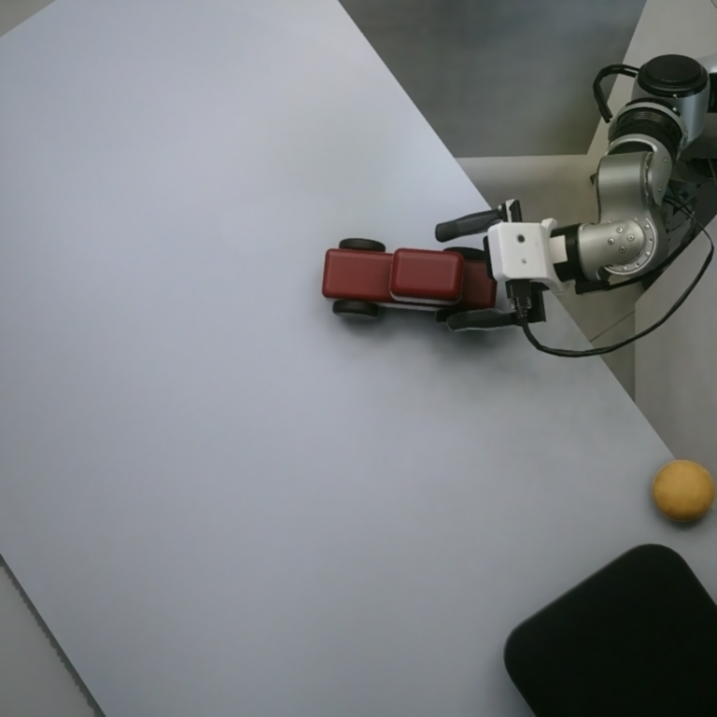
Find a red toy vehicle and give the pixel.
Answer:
(409, 280)

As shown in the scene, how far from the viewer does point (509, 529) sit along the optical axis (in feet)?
4.091

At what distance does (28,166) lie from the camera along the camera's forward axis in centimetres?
131.8

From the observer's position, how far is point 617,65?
4.152 ft

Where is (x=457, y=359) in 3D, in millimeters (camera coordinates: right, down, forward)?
(96, 1, 1269)

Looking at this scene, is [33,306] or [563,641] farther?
[33,306]

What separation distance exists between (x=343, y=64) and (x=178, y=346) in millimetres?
326

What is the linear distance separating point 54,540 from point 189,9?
1.794 feet

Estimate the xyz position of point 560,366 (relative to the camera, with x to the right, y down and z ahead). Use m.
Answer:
(0.195, 0.008, 1.262)

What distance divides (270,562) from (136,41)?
0.540 meters

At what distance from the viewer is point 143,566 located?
126.4 centimetres

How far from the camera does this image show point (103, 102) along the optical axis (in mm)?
1322

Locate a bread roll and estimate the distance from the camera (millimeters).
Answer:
(680, 501), 1209 millimeters

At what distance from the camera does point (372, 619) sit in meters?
1.245

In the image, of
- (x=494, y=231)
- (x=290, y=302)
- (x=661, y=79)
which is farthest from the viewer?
(x=290, y=302)

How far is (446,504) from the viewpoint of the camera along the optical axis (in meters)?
1.253

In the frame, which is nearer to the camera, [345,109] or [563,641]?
[563,641]

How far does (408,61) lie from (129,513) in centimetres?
81.9

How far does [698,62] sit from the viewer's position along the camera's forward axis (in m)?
1.230
